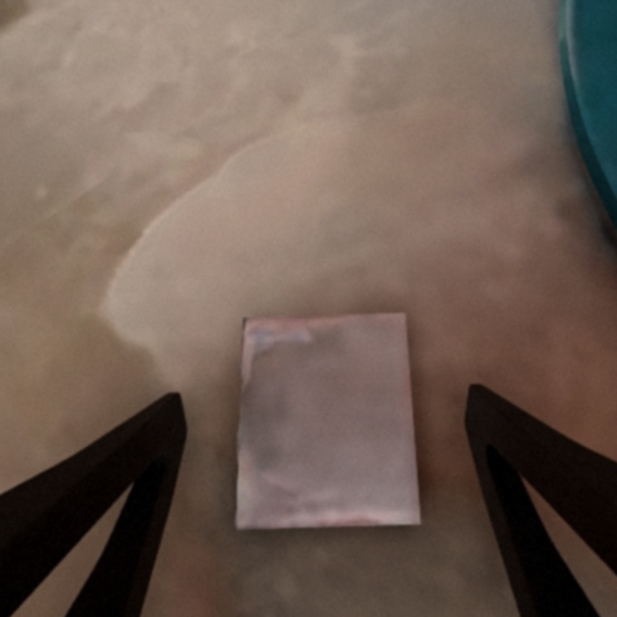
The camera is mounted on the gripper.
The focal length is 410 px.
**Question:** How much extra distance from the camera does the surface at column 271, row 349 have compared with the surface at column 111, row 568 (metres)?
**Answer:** ~0.035 metres

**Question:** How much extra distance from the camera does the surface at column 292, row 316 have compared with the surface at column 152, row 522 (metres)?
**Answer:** ~0.029 metres

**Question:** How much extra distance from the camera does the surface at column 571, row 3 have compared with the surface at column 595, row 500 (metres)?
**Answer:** ~0.065 metres

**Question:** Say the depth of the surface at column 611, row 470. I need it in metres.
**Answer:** ~0.066 metres

